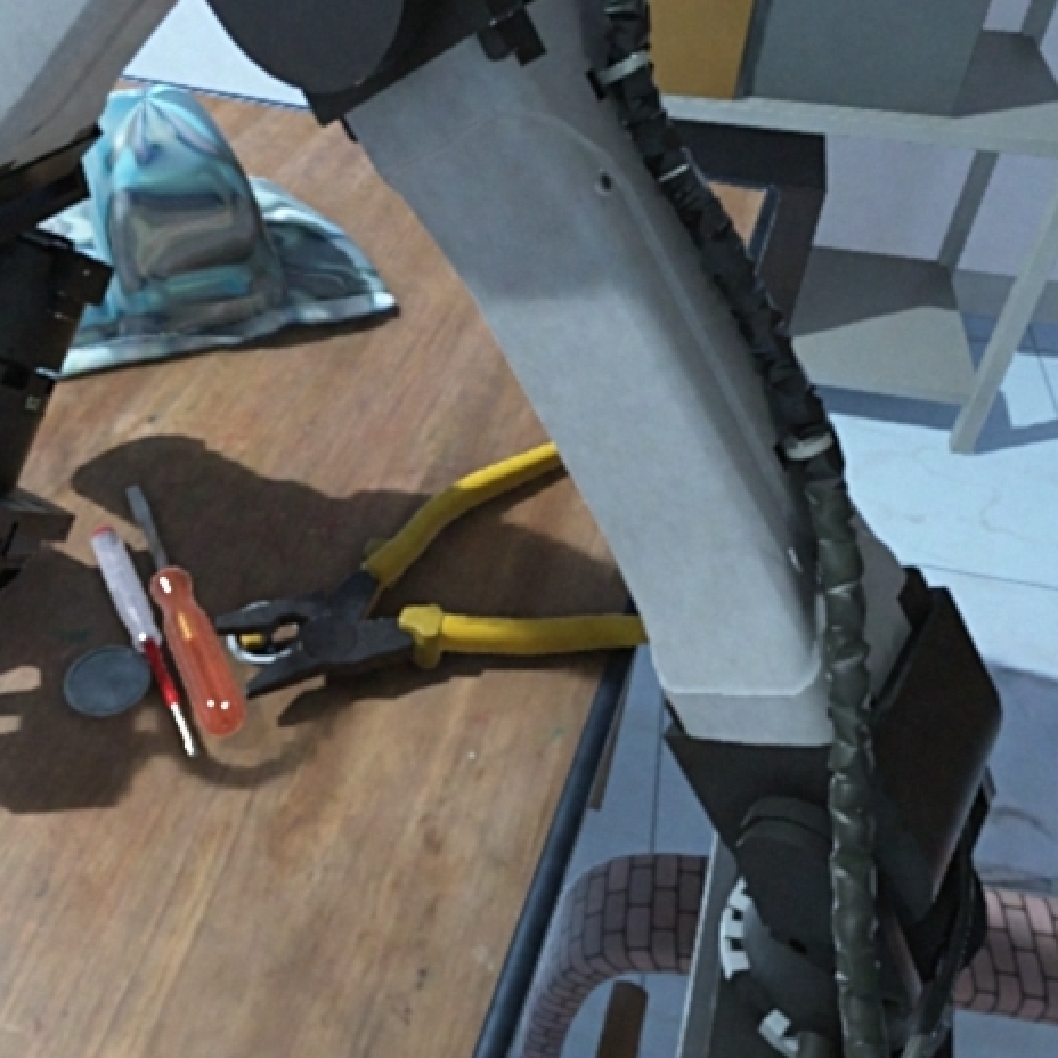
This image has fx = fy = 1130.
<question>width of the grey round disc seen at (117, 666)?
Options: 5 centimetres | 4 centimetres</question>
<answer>4 centimetres</answer>
